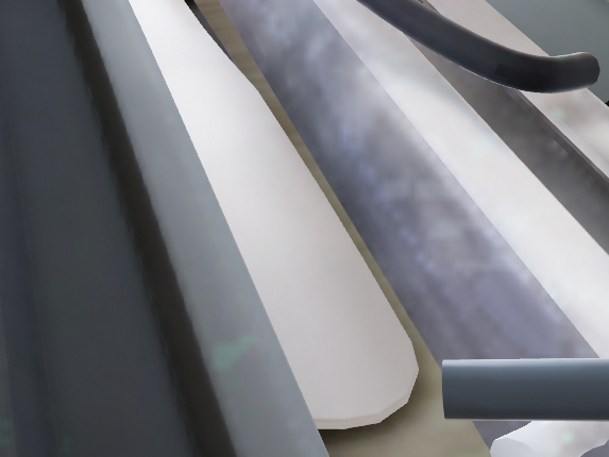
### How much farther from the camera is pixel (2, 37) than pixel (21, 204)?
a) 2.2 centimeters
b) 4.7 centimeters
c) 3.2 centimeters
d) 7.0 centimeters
b)

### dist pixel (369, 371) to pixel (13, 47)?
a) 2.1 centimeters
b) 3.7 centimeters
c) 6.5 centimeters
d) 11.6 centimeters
d)

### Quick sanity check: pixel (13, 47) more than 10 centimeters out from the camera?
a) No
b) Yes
b)

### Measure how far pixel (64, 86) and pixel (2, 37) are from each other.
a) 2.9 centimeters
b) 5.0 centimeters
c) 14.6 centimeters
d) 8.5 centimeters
a)

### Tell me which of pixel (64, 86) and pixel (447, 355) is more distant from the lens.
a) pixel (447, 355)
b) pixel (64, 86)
b)

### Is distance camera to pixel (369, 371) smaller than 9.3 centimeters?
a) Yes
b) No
b)

